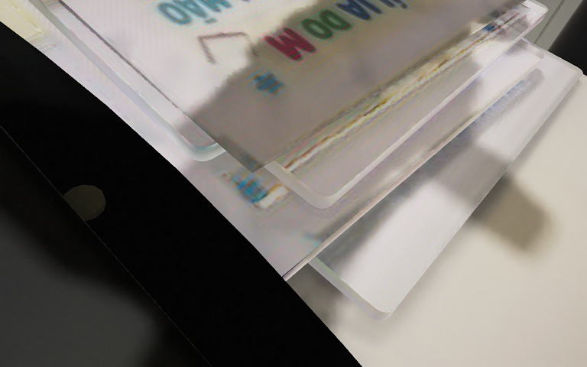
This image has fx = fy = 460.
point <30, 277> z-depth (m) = 0.083
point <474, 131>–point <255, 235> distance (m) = 0.125
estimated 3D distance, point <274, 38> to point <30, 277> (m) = 0.128
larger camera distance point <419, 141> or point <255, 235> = point <419, 141>
